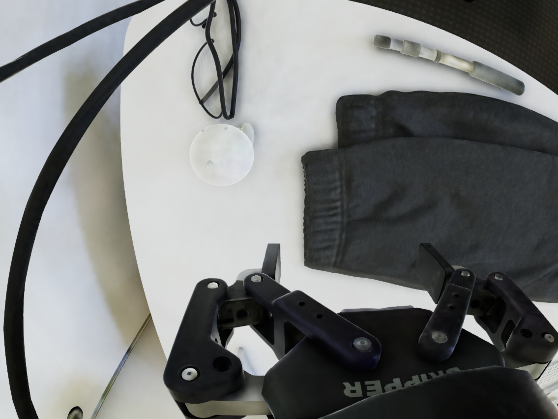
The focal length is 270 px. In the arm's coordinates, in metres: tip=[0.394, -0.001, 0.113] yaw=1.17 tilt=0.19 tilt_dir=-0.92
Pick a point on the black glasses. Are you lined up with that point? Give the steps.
Black glasses: at (211, 101)
Spot straight below the gripper: (344, 201)
Gap right in the image: about -0.114 m
Gap up in the image: about 0.087 m
Image right, in the arm's axes = (cos(yaw), sin(yaw)) = (cos(1.17), sin(1.17)) = (0.390, 0.921)
Image up, in the arm's axes = (-sin(yaw), cos(yaw)) = (-0.921, 0.390)
Move = gap right * image right + gap up * image up = -0.114 * (0.390, 0.921) + 0.087 * (-0.921, 0.390) = (-0.125, -0.071) m
New position = tip + move = (0.394, -0.001) + (-0.125, -0.071) = (0.269, -0.072) m
Distance to move = sqrt((-0.125)^2 + (-0.071)^2) = 0.144 m
Lined up (within 0.02 m)? 0.144 >= 0.02, so no
